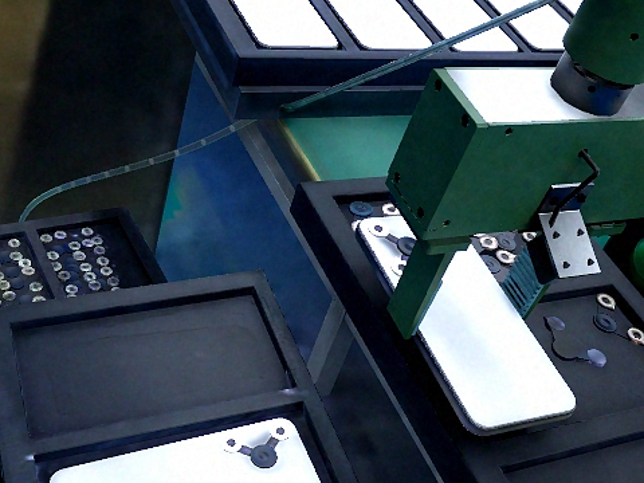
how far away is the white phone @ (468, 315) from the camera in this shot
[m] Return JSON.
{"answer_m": 0.552}
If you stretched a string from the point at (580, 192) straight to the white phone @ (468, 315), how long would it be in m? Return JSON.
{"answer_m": 0.114}
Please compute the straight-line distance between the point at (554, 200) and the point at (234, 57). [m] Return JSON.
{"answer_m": 0.344}
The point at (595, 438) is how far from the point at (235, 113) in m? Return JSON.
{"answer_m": 0.370}
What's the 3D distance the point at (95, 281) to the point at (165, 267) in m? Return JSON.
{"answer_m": 0.653}
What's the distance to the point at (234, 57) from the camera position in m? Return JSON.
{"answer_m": 0.728}
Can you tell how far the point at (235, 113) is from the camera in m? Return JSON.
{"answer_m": 0.748}
